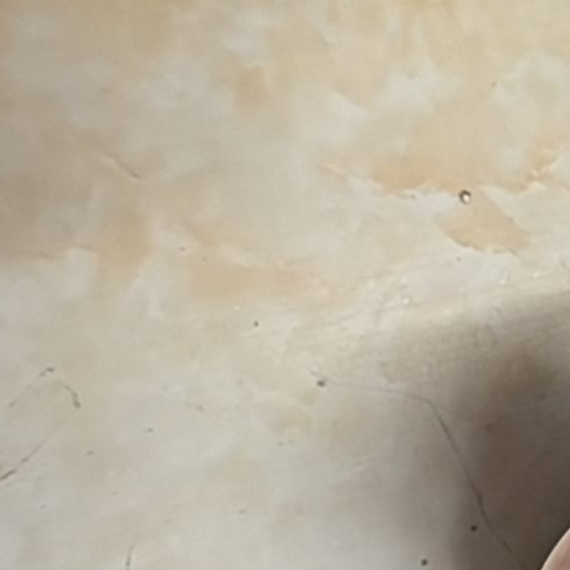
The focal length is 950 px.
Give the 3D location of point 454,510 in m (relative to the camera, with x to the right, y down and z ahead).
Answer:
(0.048, 0.064, 0.260)

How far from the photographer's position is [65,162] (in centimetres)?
23.5

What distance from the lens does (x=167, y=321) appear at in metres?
0.241

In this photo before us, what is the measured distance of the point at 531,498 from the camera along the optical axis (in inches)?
10.52

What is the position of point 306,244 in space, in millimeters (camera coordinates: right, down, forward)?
(6, -10, 251)

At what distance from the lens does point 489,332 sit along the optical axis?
0.265 m

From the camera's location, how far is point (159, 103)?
24.2 centimetres

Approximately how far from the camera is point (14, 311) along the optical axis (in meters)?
0.231

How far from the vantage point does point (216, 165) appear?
0.804ft

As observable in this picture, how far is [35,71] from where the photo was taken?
0.234 metres

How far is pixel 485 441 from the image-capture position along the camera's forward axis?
0.264 meters

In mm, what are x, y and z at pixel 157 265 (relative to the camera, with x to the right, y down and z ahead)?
(-31, -4, 240)
